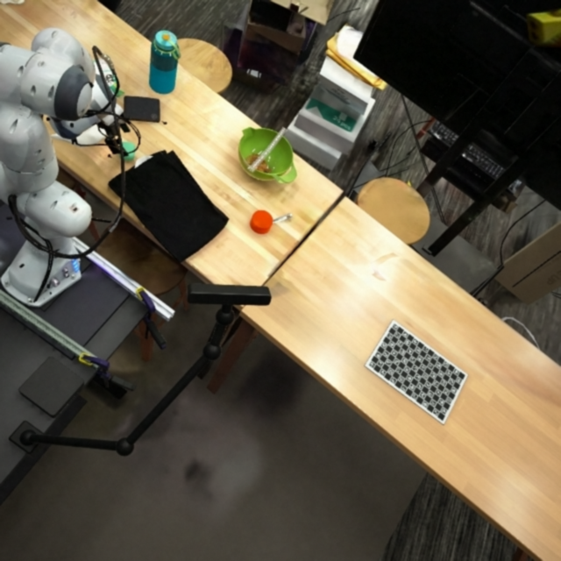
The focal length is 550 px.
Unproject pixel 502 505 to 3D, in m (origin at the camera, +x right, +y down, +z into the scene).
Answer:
(0.655, 0.662, 1.621)

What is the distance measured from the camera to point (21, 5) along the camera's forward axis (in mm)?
1946

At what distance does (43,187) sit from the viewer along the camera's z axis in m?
1.201

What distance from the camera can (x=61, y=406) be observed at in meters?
1.452

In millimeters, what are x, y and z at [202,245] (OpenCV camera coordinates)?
(-244, -107, 1708)

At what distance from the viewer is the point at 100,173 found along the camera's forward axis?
174.6 centimetres

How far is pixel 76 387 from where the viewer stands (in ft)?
4.864

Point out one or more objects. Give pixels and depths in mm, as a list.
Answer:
- red measuring cup (257, 224): 1775 mm
- black folded cloth (191, 216): 1743 mm
- green bowl (280, 161): 1922 mm
- black portable drive (145, 107): 1878 mm
- calibration board (415, 364): 1744 mm
- blue water bottle (166, 69): 1838 mm

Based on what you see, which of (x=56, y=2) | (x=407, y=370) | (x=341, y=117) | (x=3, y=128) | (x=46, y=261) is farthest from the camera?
(x=341, y=117)

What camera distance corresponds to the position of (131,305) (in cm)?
165.5

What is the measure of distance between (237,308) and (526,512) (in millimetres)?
1052

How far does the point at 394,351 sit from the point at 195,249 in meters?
0.705

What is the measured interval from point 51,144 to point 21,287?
1.781ft

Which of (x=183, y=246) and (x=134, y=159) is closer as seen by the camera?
(x=183, y=246)

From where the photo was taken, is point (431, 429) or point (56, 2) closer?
point (431, 429)

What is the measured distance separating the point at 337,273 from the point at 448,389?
0.508 metres

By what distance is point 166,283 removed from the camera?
2000 mm

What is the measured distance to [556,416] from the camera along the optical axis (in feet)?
5.894
